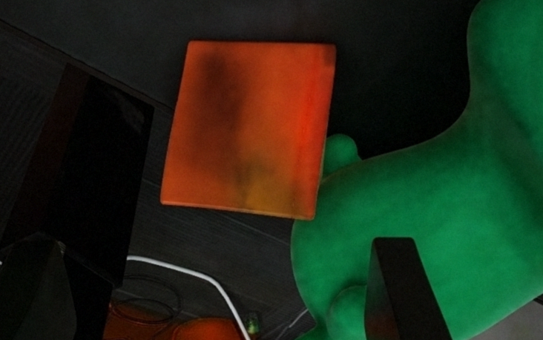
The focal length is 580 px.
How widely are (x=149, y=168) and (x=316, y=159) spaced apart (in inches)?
45.12

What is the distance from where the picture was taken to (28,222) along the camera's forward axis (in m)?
0.411

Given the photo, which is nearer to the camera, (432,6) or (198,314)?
(432,6)

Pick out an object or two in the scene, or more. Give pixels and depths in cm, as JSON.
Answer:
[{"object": "orange-red block", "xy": [268, 105], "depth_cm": 15.4}]

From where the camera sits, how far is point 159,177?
4.209ft

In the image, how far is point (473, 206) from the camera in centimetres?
14.4

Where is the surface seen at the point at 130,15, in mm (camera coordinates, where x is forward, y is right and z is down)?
(155, -37, -41)

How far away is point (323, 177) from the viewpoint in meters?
0.186

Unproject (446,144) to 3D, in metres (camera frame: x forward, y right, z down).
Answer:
(0.150, 0.045, -0.007)

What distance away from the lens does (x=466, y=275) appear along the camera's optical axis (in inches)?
5.86

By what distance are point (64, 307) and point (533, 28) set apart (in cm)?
9.8

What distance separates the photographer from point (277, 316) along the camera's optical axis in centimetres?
174.1

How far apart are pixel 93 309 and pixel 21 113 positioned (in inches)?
33.13

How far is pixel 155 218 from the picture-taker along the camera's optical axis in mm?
1388

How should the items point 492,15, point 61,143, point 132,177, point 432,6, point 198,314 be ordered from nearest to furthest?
point 492,15
point 432,6
point 61,143
point 132,177
point 198,314

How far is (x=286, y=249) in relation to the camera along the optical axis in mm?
1494

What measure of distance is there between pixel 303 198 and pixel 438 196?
0.034 metres

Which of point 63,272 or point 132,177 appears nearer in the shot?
point 63,272
